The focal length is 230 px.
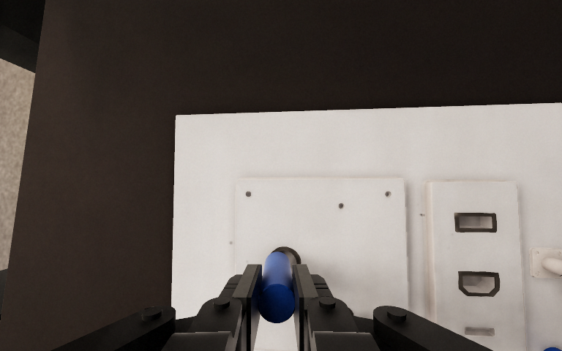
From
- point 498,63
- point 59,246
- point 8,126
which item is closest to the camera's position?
point 498,63

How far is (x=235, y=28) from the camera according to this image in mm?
176

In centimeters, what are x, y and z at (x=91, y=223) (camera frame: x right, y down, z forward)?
(-14.9, 3.8, 17.9)

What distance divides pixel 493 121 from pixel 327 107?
0.107 meters

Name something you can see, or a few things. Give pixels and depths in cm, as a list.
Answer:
- blue cylinder (279, 276): 10.4 cm

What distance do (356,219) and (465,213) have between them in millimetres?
65

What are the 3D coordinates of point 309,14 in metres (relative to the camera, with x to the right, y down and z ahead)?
(0.021, -0.120, 0.171)

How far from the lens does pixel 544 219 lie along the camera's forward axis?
143mm

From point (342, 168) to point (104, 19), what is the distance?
0.739 feet

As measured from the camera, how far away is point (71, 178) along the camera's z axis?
182 millimetres

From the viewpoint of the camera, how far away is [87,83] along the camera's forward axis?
0.608 ft

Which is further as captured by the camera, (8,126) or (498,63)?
(8,126)

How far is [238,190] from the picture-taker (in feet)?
0.505

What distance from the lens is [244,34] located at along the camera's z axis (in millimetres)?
175

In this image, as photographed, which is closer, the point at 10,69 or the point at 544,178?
the point at 544,178

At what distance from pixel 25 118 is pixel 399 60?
1584 millimetres

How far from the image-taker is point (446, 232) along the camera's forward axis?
0.461ft

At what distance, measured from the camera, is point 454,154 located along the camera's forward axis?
0.150 metres
